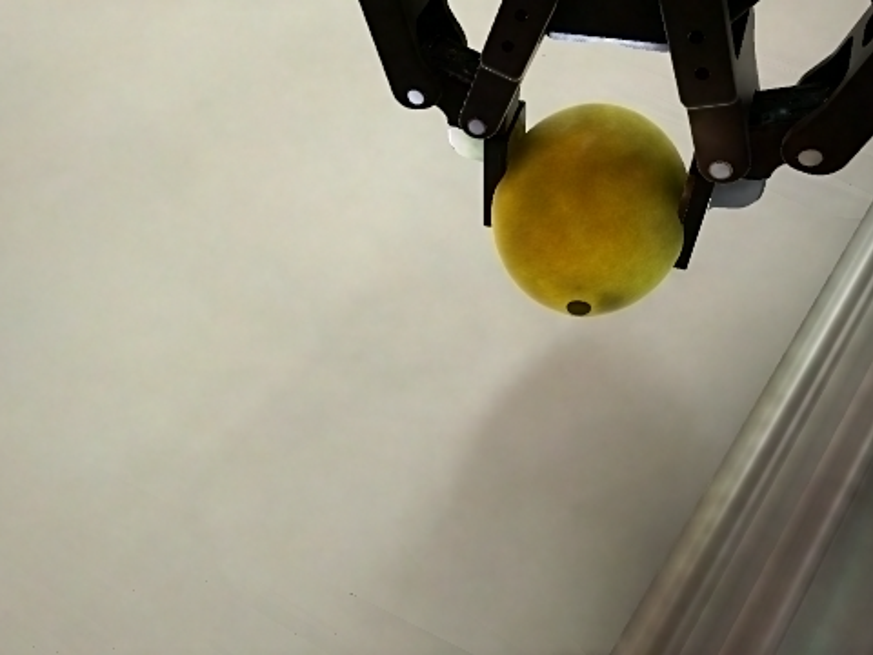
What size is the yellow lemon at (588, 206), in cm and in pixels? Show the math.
True span: about 6.3 cm
Endpoints: (582, 316), (594, 101)
Apparent span = sqrt((594 - 582)^2 + (316 - 101)^2) = 215 px
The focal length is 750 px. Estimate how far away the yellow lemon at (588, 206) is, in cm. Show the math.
Depth = focal length * true span / apparent span = 750 * 6.3 / 215 = 22.0 cm
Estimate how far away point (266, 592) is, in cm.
25.0
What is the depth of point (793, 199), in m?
0.285
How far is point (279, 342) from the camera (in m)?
0.306
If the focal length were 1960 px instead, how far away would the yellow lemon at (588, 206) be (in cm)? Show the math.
Depth = focal length * true span / apparent span = 1960 * 6.3 / 215 = 57.4 cm
